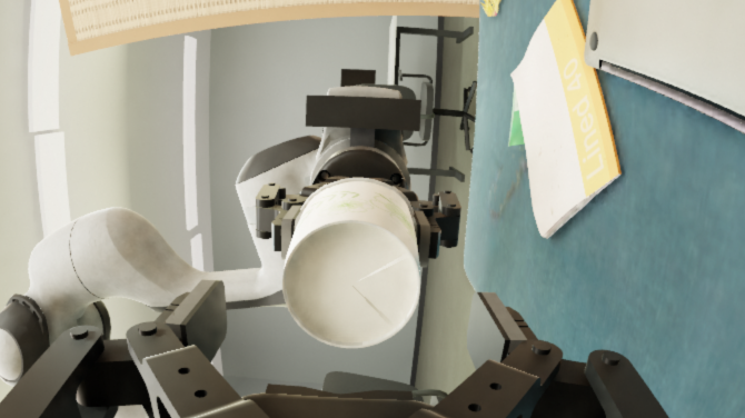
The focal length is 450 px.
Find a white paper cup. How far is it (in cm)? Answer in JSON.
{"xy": [337, 304], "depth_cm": 17.6}
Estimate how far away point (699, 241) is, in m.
0.205
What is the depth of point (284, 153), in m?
0.441
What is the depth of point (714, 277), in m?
0.191
